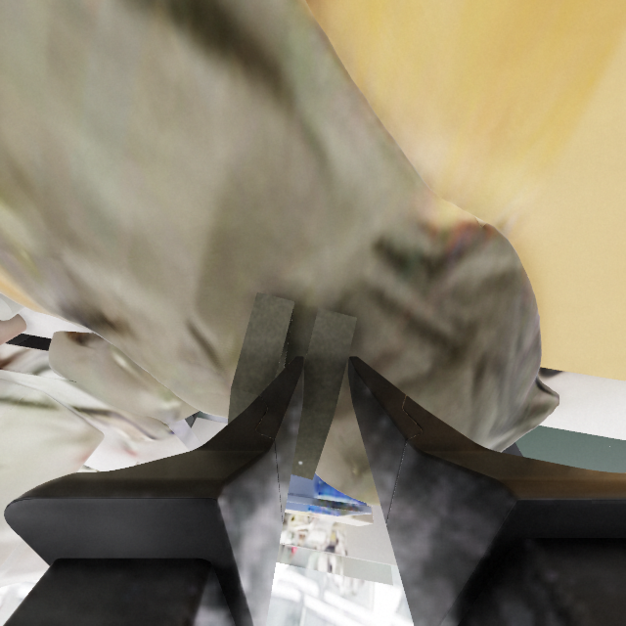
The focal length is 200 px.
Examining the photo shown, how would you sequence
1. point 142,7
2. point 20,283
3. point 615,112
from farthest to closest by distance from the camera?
point 20,283 > point 615,112 > point 142,7

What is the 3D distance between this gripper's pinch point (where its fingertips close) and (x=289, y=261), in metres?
0.057

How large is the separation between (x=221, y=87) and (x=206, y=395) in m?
0.222

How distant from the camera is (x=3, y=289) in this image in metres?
0.168

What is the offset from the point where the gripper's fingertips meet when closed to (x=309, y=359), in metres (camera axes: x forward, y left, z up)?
(0.003, 0.008, 0.002)

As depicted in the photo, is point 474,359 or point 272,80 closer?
point 272,80

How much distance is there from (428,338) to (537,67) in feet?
0.407

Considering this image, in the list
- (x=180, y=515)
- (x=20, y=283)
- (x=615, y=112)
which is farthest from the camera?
(x=20, y=283)

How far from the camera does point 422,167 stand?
0.108 metres

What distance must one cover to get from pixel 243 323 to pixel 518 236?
0.184 metres

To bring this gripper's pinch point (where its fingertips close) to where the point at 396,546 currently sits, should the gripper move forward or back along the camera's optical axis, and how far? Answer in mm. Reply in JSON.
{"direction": "back", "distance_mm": 45}

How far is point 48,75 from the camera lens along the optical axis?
7.3 centimetres

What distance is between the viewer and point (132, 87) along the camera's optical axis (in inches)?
2.93

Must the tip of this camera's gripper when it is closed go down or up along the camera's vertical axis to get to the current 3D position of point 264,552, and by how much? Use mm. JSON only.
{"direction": "down", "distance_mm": 27}

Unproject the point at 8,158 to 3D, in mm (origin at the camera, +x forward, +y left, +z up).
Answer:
(89, 136, 69)

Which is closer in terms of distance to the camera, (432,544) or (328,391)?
(432,544)

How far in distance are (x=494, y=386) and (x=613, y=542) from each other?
145 millimetres

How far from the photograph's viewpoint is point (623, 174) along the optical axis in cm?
10.1

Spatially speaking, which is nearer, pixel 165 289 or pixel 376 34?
pixel 376 34

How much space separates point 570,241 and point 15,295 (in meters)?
0.422

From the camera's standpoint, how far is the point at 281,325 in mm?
105

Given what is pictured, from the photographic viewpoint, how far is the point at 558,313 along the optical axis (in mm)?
158

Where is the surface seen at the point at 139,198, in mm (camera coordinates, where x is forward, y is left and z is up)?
(94, 82, 54)

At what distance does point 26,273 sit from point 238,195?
0.554 ft

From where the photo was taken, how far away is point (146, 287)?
124 mm

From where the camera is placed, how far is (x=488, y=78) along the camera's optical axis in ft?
0.281

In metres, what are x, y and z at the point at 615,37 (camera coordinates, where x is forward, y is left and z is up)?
(0.076, -0.115, 0.105)
